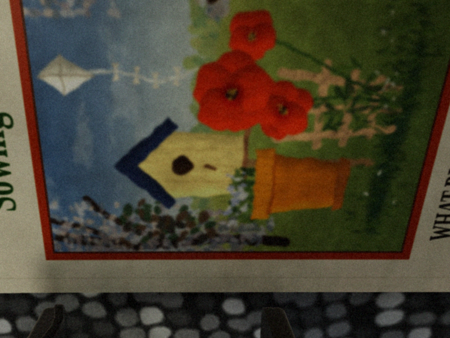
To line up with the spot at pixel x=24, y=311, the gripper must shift left.
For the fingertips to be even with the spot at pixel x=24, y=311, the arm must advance 2.4 centimetres.
